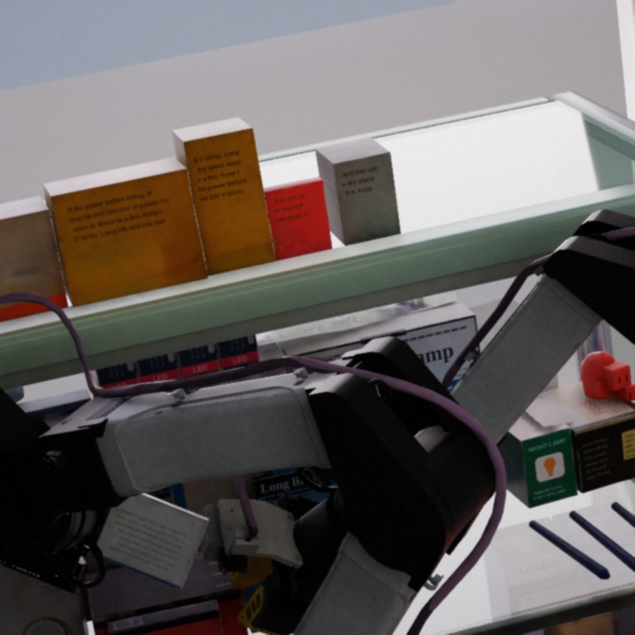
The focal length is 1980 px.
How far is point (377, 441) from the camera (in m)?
1.177
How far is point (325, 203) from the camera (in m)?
1.575
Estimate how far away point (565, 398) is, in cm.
199.2
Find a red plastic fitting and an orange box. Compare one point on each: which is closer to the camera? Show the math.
Red plastic fitting: pixel (599, 374), depth ≈ 195.9 cm
Orange box: pixel (98, 254), depth ≈ 153.0 cm
Depths: 153.0 < 195.9
Answer: orange box
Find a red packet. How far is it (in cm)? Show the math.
Position in the image: (303, 217)
Edge pixels: (292, 182), (305, 254)
Size in pixels = √((305 - 292)² + (254 - 182)²) = 73 px
Actual size ≈ 5.9 cm
Depth = focal length × actual size / size in pixels = 1980 × 5.9 / 73 = 160.0 cm
